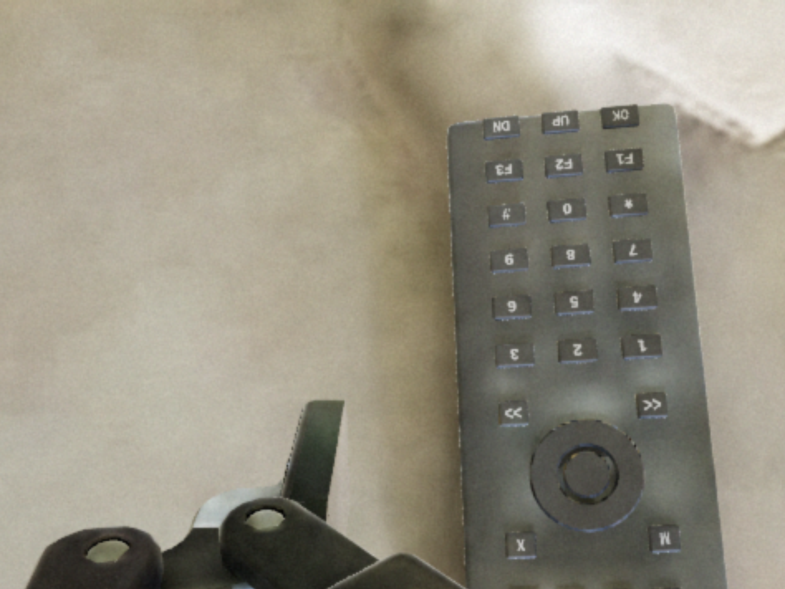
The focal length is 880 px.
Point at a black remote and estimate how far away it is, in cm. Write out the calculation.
Pixel: (605, 371)
Edge pixels: (457, 383), (703, 357)
Apparent span = sqrt((703 - 457)^2 + (383 - 357)^2) = 247 px
Physical span: about 5.4 cm
Depth = focal length * physical span / apparent span = 880 * 5.4 / 247 = 19.2 cm
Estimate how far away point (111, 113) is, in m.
0.25
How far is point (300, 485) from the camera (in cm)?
12.6
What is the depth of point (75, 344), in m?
0.23
